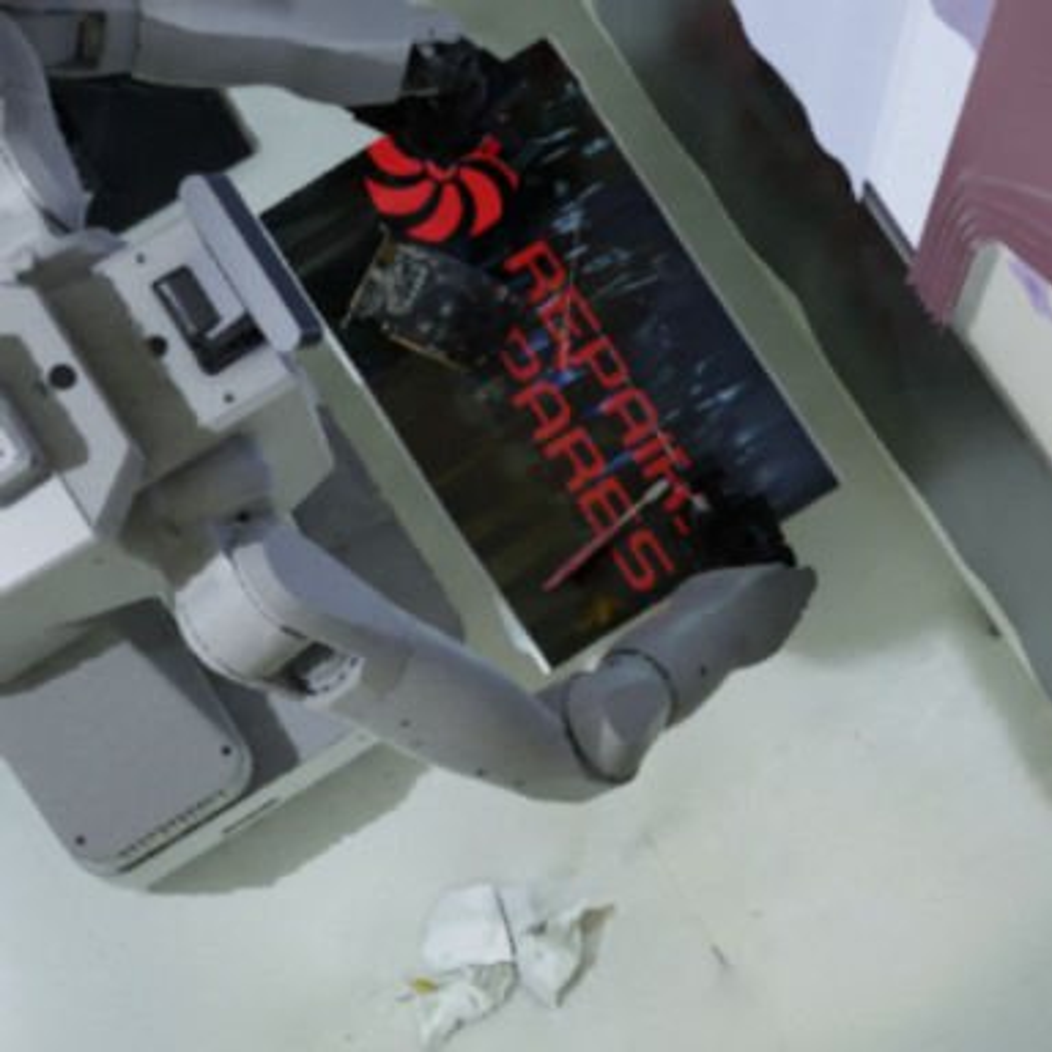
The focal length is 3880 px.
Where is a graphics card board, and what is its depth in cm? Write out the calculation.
Position in the image: (398, 294)
Opposite edges: (419, 351), (455, 260)
Apparent size = sqrt((455 - 419)**2 + (351 - 260)**2) = 98 px
Physical size ~ 11.1 cm
Depth = focal length * physical size / apparent size = 3880 * 11.1 / 98 = 439.5 cm
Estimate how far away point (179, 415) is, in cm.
336.7
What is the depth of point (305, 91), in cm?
396.1
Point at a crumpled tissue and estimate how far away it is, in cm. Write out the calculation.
Position in the image: (434, 1017)
Opposite edges: (419, 1022), (509, 967)
Apparent size = sqrt((509 - 419)**2 + (1022 - 967)**2) = 105 px
Physical size ~ 12.0 cm
Depth = focal length * physical size / apparent size = 3880 * 12.0 / 105 = 443.4 cm
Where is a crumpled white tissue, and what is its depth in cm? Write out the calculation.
Position in the image: (562, 957)
Opposite edges: (528, 987), (571, 906)
Apparent size = sqrt((571 - 528)**2 + (987 - 906)**2) = 92 px
Physical size ~ 11.0 cm
Depth = focal length * physical size / apparent size = 3880 * 11.0 / 92 = 463.9 cm
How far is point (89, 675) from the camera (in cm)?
406.0
